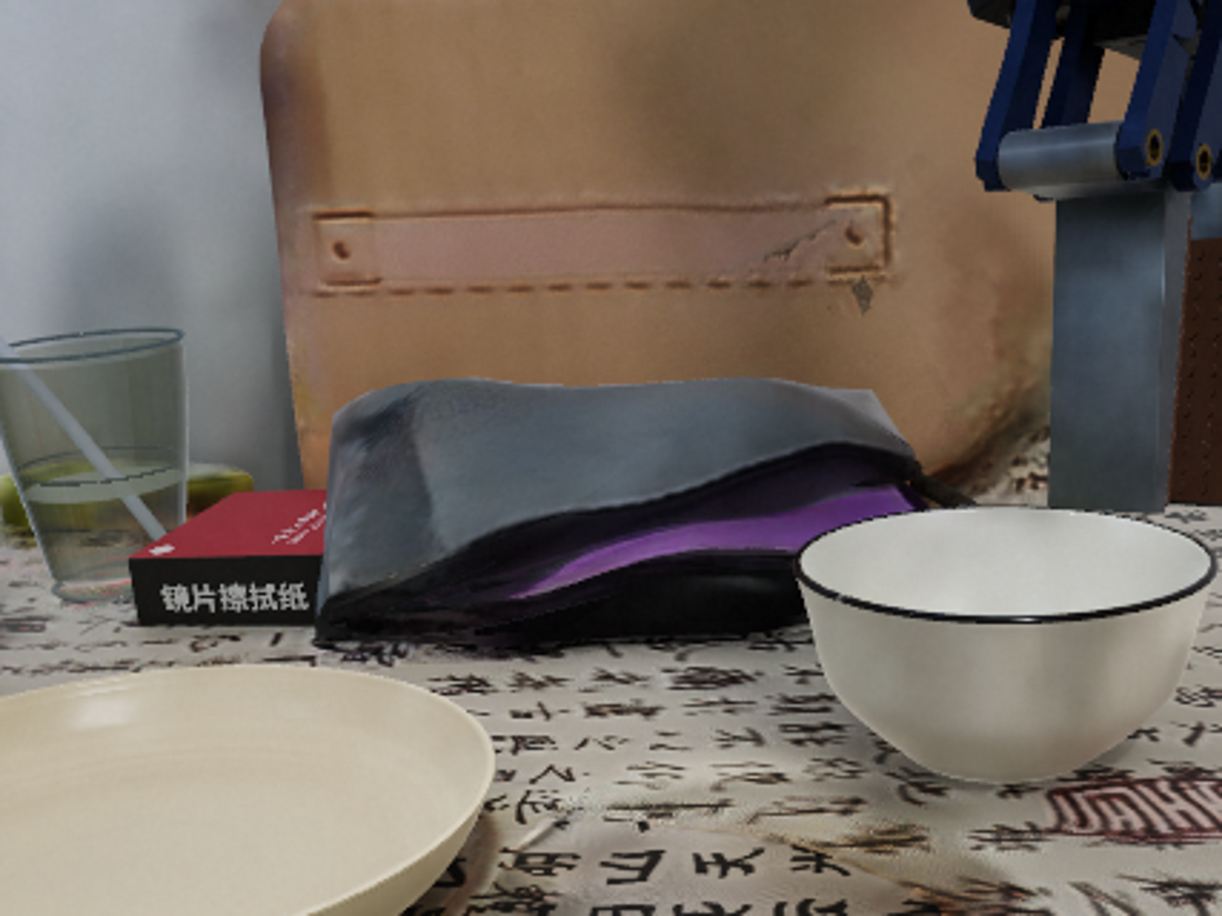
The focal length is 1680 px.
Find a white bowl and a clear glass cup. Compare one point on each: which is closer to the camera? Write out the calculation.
White bowl: at (1031, 608), depth: about 52.5 cm
Clear glass cup: at (93, 453), depth: about 68.8 cm
Depths: 52.5 < 68.8
Answer: white bowl
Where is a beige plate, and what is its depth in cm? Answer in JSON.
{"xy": [256, 802], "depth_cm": 47.9}
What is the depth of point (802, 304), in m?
0.723
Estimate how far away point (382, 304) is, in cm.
73.4
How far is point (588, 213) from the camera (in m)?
0.715
